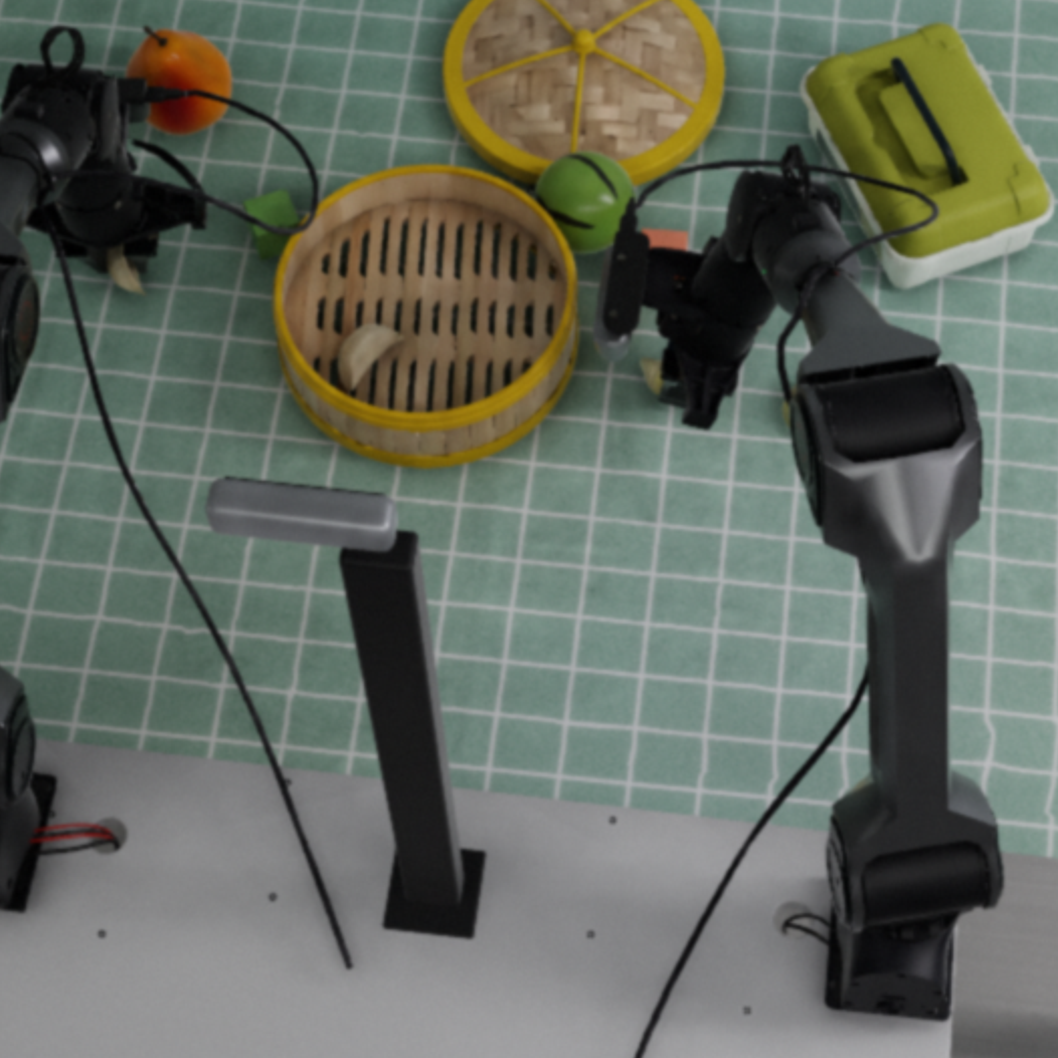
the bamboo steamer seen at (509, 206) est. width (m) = 0.21
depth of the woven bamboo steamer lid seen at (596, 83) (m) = 1.90
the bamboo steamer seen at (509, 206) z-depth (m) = 1.84
